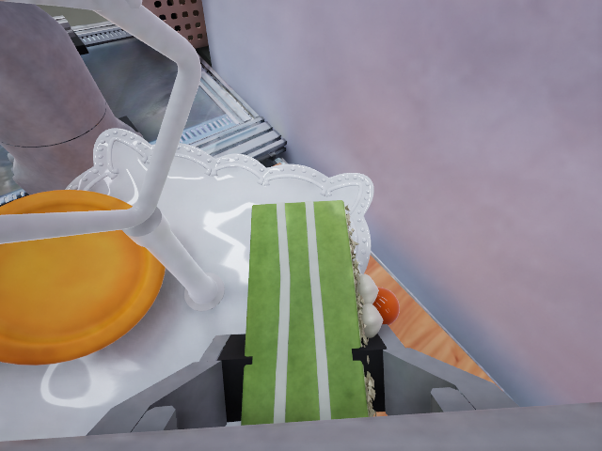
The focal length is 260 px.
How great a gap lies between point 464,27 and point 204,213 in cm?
26.8

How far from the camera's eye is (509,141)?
0.786 ft

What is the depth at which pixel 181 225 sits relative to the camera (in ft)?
0.45

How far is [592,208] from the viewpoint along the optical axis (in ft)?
0.72

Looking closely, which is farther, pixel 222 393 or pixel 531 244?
pixel 531 244

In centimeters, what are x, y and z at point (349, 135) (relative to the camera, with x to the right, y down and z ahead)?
(7.4, -13.7, 39.3)

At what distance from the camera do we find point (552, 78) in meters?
0.20

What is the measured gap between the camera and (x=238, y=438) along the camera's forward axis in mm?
35

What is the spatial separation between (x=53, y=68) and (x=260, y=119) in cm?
36.8

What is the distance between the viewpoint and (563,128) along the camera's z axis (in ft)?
0.68

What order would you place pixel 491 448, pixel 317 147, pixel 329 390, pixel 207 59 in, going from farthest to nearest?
1. pixel 207 59
2. pixel 317 147
3. pixel 329 390
4. pixel 491 448

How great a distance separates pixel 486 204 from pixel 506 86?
0.388ft

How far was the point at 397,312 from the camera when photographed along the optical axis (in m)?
0.08

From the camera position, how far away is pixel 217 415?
0.07 meters

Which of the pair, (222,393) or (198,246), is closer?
(222,393)

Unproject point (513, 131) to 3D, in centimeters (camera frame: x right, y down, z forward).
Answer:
(19.2, -8.6, 23.4)

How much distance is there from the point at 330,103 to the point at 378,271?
0.894ft
